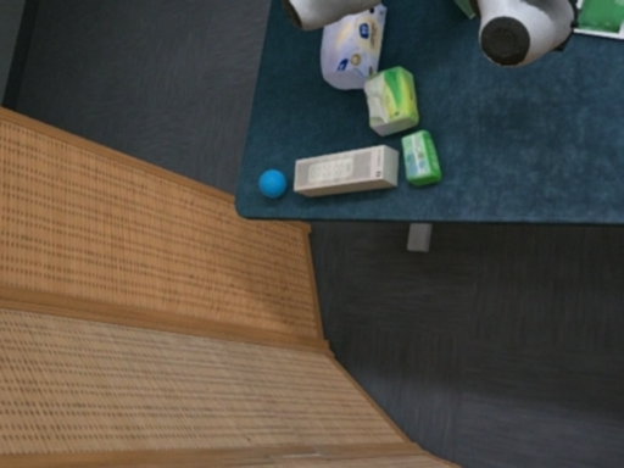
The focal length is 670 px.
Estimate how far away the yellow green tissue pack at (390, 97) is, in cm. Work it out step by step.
Actual size ≈ 14.0 cm
Edge pixels: (386, 69), (396, 131)
Apparent size = sqrt((396 - 386)^2 + (131 - 69)^2) = 63 px
Depth = focal length * actual size / apparent size = 670 * 14.0 / 63 = 148.9 cm
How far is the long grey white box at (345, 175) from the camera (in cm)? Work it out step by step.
Actual size ≈ 9.2 cm
Edge pixels: (343, 152), (348, 192)
Apparent size = sqrt((348 - 343)^2 + (192 - 152)^2) = 40 px
Depth = focal length * actual size / apparent size = 670 * 9.2 / 40 = 154.1 cm
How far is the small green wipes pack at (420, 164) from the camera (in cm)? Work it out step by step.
Actual size ≈ 11.6 cm
Edge pixels: (414, 132), (425, 183)
Apparent size = sqrt((425 - 414)^2 + (183 - 132)^2) = 52 px
Depth = focal length * actual size / apparent size = 670 * 11.6 / 52 = 149.5 cm
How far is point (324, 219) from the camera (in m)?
1.596
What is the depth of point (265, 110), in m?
1.798
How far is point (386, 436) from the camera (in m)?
2.057
